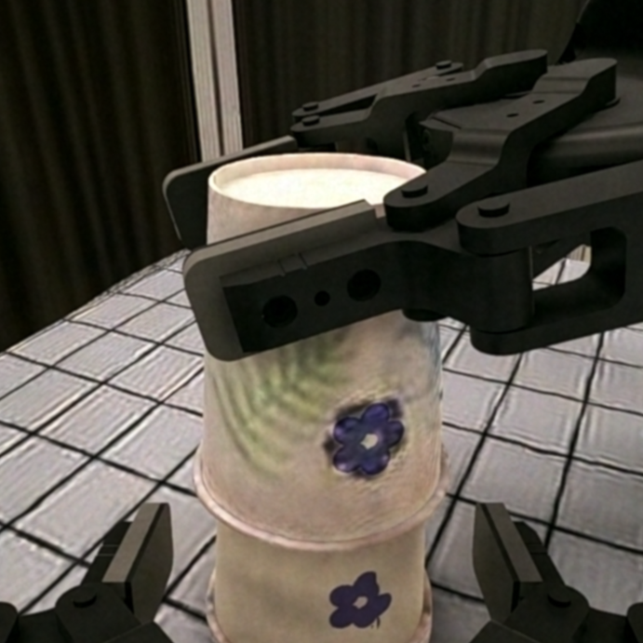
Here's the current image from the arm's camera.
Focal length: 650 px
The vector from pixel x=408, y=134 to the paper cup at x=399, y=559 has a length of 13 centimeters.
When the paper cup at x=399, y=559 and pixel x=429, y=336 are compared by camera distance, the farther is the paper cup at x=399, y=559.
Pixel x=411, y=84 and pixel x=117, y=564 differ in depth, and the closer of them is pixel x=117, y=564.
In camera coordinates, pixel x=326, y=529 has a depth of 16 centimeters.
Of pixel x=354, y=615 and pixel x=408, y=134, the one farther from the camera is pixel x=408, y=134.
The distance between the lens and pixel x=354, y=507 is 15 centimeters.
